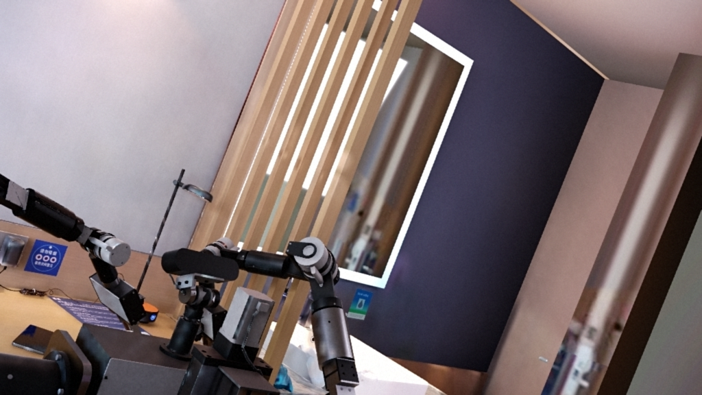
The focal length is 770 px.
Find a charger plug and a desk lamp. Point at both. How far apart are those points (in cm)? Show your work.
Charger plug: pixel (11, 258), depth: about 206.9 cm
Desk lamp: pixel (189, 188), depth: about 226.5 cm
Gap across the image: about 47.6 cm
Depth gap = 226.5 - 206.9 = 19.6 cm
Total distance = sqrt(gap across the image^2 + depth gap^2) = sqrt(47.6^2 + 19.6^2) = 51.5 cm
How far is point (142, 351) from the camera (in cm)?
140.1
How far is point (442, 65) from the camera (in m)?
3.04
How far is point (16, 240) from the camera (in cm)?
206.7
